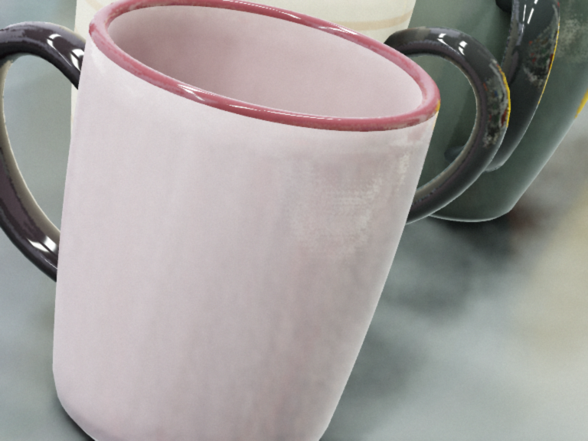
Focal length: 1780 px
which one is more distant point column 299, row 27 or point column 318, row 117
Probably point column 299, row 27.
Find the distance between point column 524, row 398 and the camera.
Depth: 45.8 centimeters.
Let me know how far beyond point column 85, row 247 point column 445, row 216 sits along the viewing direction.
Estimated 18.6 centimeters.
What's the depth of point column 272, row 10 in this frame?
Roughly 41.0 centimeters.
Need depth of point column 446, row 390 from the camera.
I'd say 45.2 centimeters.
Between point column 524, row 398 and point column 299, row 27, what's the distance?
Around 11.7 centimeters, point to point.
